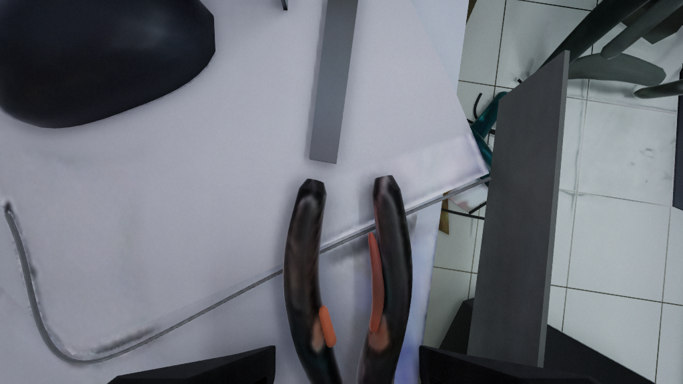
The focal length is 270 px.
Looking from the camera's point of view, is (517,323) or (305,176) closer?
(517,323)

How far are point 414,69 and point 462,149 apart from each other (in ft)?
0.153

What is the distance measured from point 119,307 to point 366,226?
124 mm

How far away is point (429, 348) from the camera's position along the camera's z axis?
11.5 centimetres

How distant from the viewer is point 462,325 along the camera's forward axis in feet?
2.477

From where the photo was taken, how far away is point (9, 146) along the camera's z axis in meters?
0.133

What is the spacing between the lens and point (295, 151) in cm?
13.4

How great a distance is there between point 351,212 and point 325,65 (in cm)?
7.2

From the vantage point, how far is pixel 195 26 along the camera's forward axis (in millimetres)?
121

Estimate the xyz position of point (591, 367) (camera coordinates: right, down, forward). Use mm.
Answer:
(553, 388, 599)

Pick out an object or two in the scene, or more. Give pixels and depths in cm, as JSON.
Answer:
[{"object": "metal file", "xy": [339, 43], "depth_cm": 13.0}, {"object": "pliers", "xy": [391, 282], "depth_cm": 11.4}]

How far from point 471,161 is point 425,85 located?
0.044m

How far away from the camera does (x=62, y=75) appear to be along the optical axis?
0.358ft

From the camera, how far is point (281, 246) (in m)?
0.131

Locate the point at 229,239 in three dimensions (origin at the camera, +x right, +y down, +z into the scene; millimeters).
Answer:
(-54, 23, 131)

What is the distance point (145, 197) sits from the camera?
0.132 metres

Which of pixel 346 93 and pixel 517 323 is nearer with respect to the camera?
pixel 517 323
